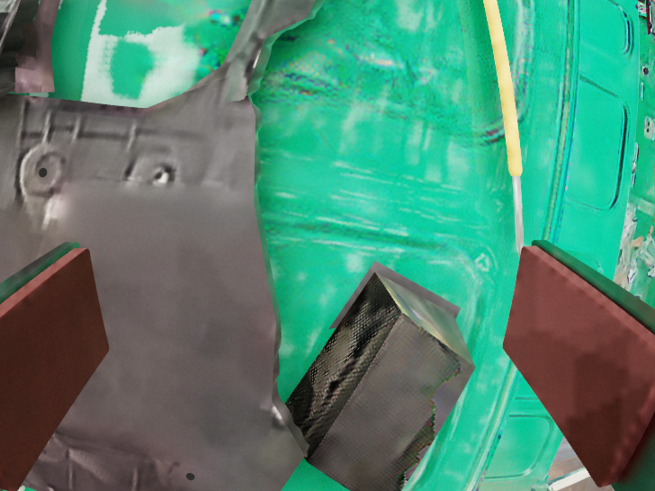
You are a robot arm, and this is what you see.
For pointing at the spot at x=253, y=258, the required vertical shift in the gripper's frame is down.
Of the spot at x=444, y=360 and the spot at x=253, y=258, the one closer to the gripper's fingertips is the spot at x=253, y=258.
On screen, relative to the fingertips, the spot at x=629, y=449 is lower.
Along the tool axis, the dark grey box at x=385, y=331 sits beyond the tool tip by 0.067 meters.
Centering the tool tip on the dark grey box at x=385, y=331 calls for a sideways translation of 0.030 meters right.
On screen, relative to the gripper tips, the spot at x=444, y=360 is lower.
